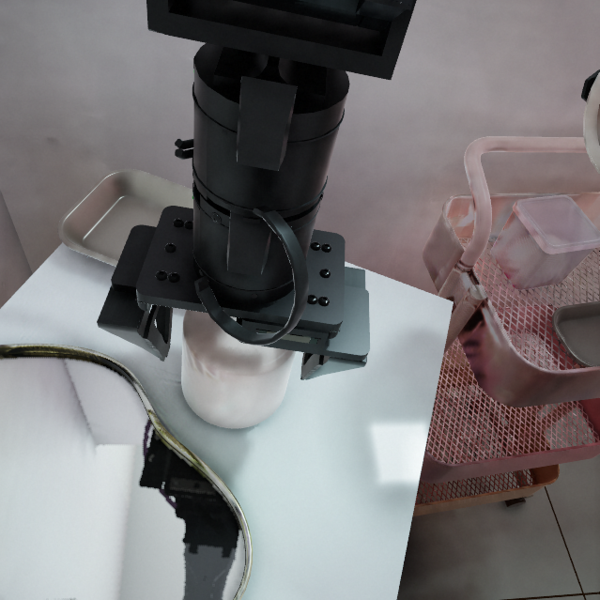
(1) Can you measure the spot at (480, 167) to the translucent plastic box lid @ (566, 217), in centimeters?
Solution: 19.4 centimeters
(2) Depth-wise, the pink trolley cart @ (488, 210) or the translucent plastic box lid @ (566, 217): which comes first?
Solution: The pink trolley cart
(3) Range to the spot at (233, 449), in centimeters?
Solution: 37.8 centimeters
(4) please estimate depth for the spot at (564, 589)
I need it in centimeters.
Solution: 118.8 centimeters
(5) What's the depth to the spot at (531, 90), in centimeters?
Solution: 68.1 centimeters
